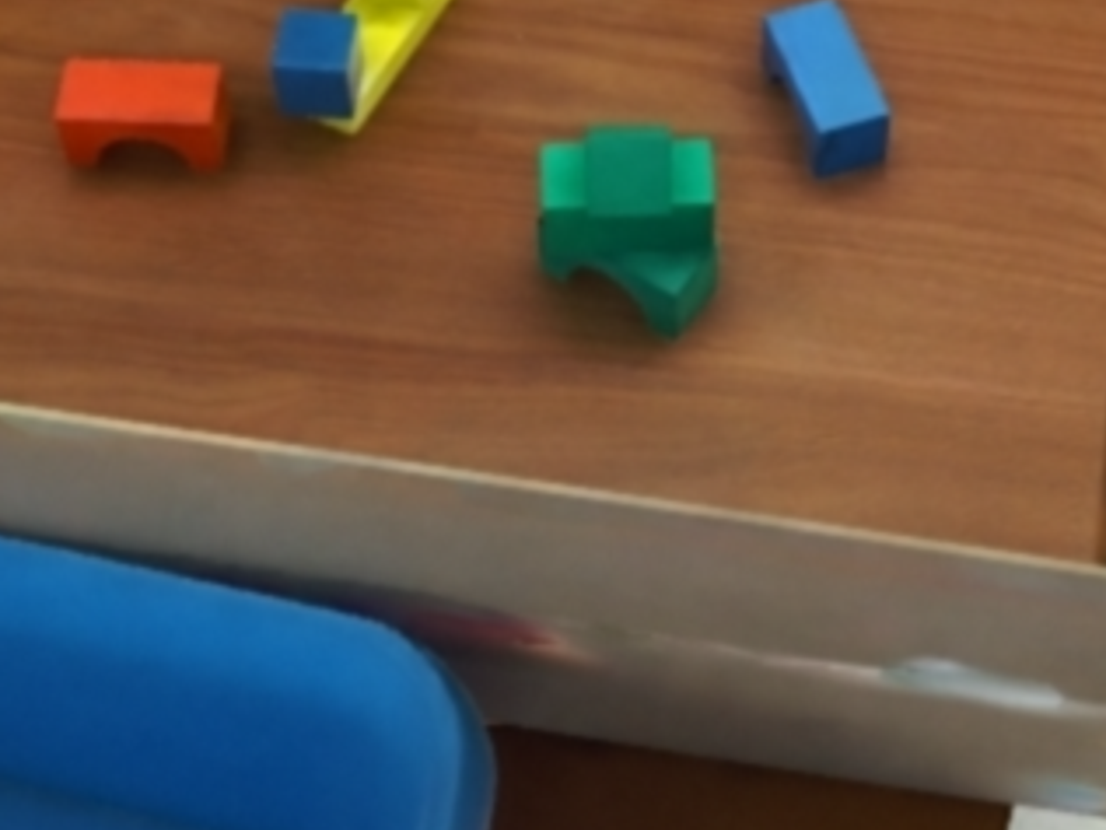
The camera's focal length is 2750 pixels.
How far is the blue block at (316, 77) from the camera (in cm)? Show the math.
Physical span ≈ 3.9 cm
Opposite edges: (316, 10), (316, 114)
Span in the image = 114 - 10 = 104 px
Distance from the camera = focal length · physical span / span in the image = 2750 · 3.9 / 104 = 103.1 cm
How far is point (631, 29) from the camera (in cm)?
107.7
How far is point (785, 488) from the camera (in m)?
0.96
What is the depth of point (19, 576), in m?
0.94
